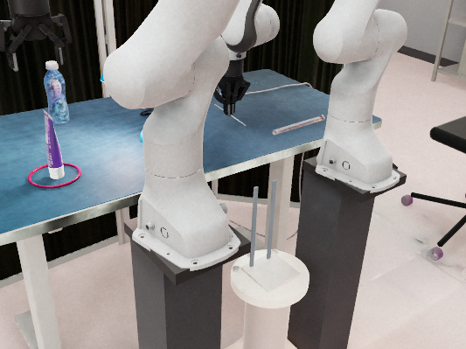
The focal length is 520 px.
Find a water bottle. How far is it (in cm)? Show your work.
Location: (61, 115)
Edge pixels: (52, 70), (60, 124)
Apparent size = √((60 - 52)² + (124 - 70)²) = 55 px
Real size ≈ 15.4 cm
Distance = focal length · real size / apparent size = 520 · 15.4 / 55 = 145.6 cm
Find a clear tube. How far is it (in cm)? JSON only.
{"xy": [304, 122], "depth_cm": 160.1}
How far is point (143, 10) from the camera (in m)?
1.877
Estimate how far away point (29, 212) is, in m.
1.105
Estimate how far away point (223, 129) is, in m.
1.553
